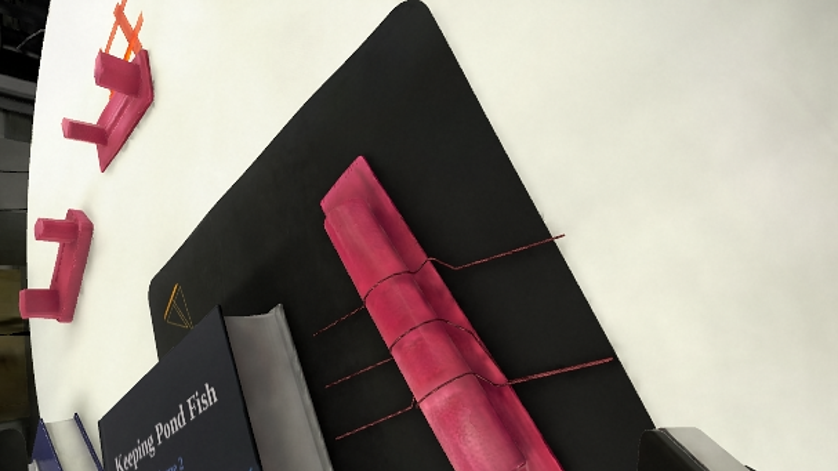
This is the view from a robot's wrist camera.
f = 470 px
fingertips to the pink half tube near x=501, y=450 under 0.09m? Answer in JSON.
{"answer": false}

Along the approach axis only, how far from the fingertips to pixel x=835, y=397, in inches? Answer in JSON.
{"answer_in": 2.5}

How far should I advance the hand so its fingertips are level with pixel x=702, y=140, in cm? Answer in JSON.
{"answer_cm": 10.4}

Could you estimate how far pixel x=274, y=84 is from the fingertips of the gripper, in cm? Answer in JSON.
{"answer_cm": 32.3}

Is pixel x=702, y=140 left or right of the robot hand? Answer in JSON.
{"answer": "right"}

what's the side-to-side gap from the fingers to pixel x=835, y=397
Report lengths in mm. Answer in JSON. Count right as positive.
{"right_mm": 145}

